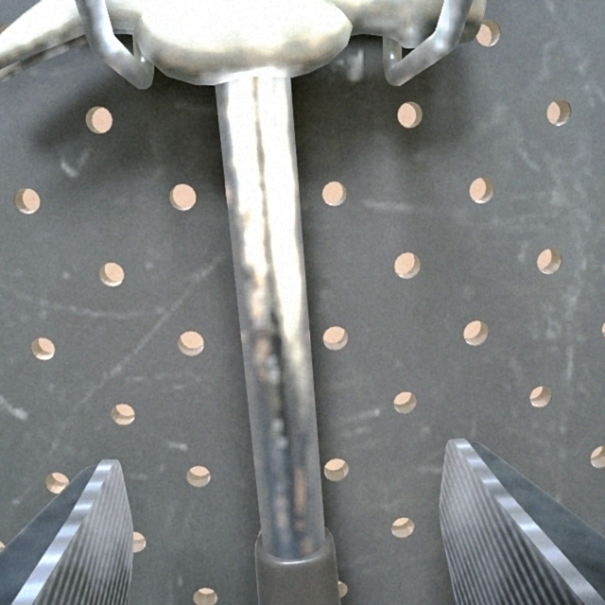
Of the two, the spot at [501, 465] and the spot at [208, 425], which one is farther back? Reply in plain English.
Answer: The spot at [208, 425].
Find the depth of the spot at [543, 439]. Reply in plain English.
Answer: Looks like 13.2 centimetres.
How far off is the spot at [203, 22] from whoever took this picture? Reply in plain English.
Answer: Somewhere near 9.2 centimetres.
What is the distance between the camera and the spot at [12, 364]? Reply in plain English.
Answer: Around 12.2 centimetres.
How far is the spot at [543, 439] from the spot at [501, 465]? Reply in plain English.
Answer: Just about 5.0 centimetres.
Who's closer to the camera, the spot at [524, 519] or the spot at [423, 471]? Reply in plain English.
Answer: The spot at [524, 519] is closer.
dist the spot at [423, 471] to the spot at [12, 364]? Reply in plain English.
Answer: About 7.6 centimetres, straight-line.
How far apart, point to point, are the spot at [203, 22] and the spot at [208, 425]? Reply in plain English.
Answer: approx 6.9 centimetres
